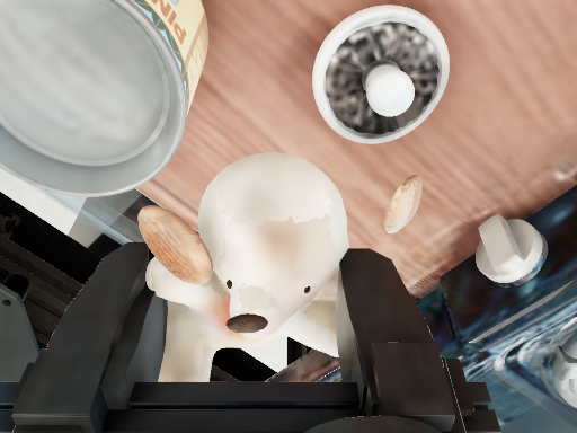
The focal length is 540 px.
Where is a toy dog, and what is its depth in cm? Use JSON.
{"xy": [273, 233], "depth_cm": 11.8}
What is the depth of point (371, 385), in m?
0.101
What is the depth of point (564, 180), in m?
0.229
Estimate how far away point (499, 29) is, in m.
0.190
